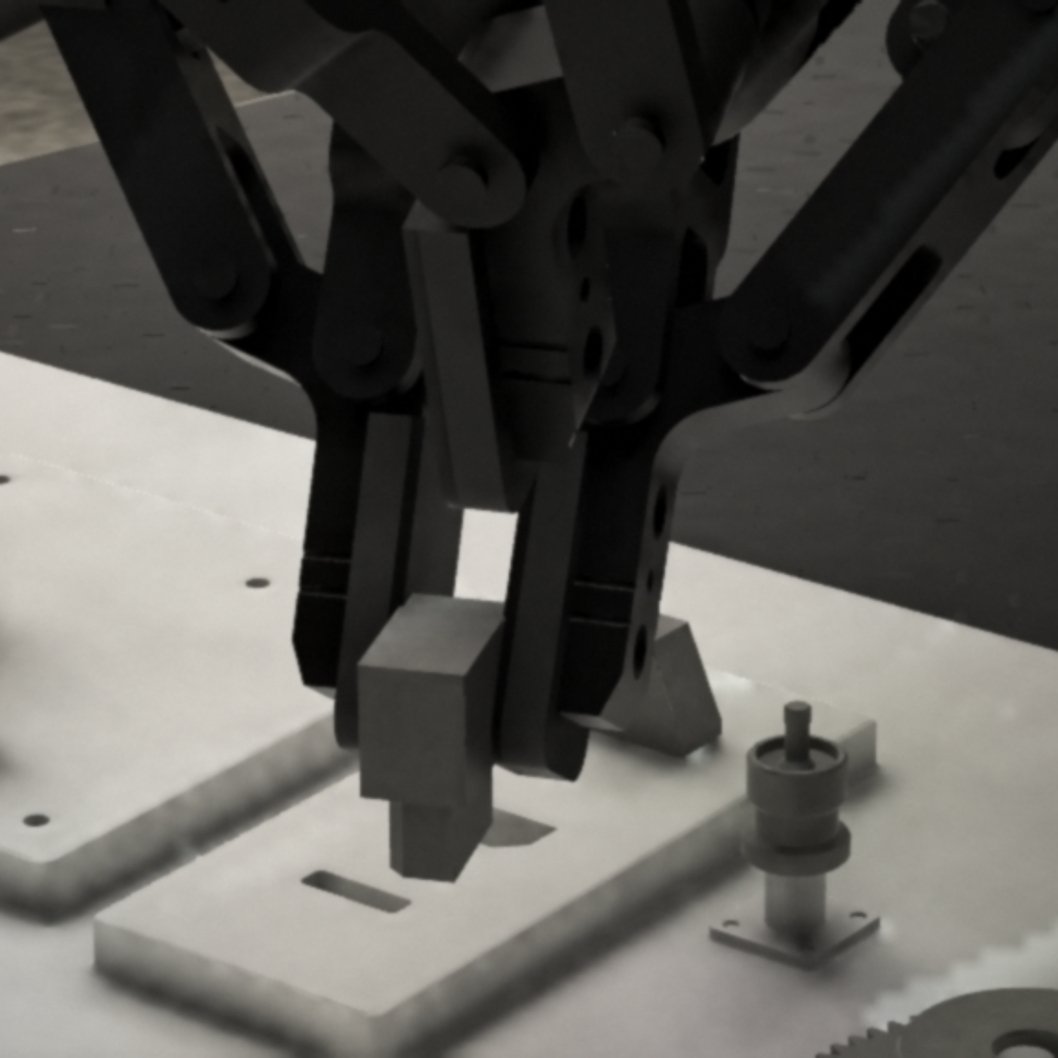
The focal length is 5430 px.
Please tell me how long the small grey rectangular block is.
~3.2 centimeters.
